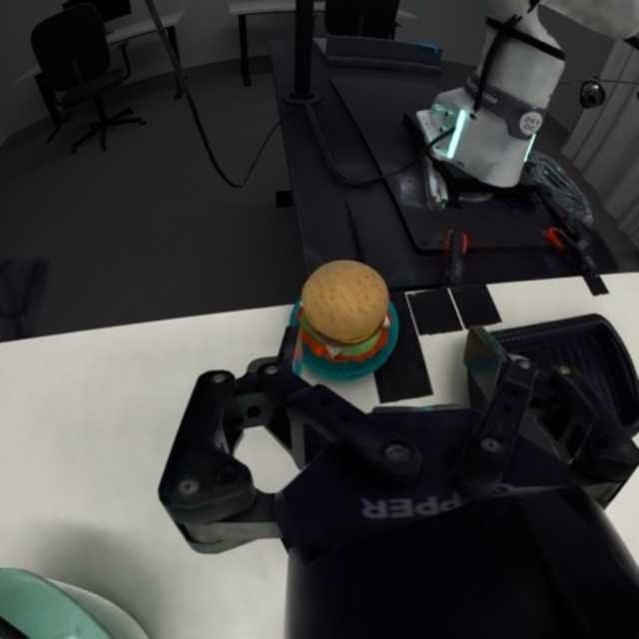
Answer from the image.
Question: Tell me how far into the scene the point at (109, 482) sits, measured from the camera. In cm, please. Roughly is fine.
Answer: 21 cm

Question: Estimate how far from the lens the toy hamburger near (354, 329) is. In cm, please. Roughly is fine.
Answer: 23 cm

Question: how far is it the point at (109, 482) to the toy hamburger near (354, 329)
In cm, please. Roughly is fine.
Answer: 24 cm

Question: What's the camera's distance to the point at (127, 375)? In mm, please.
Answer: 262 mm

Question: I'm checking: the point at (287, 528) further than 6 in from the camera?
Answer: Nope

